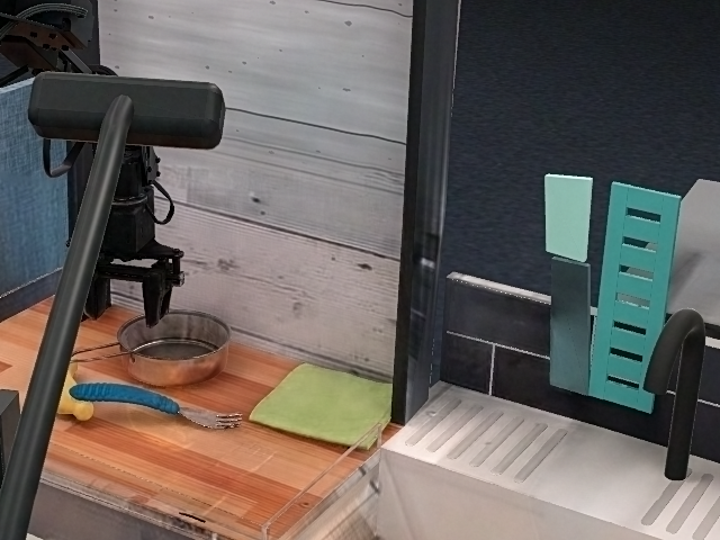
What's the depth of the surface at (200, 371) in this frame (cm)? -> 118.8 centimetres
what is distance of the round metal container located at (163, 352) to the camera
(Unit: cm) -> 124.3 centimetres
Would the surface at (601, 250) be farther from the viewpoint than the green cloth located at (362, 402)? Answer yes or no. -> yes
